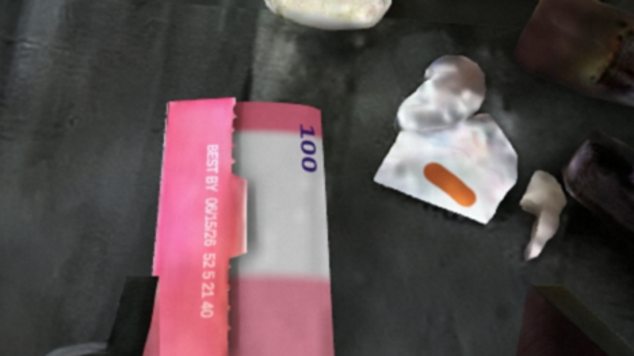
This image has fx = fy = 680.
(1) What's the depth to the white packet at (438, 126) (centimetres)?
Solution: 48.2cm
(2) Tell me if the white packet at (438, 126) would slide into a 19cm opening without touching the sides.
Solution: yes
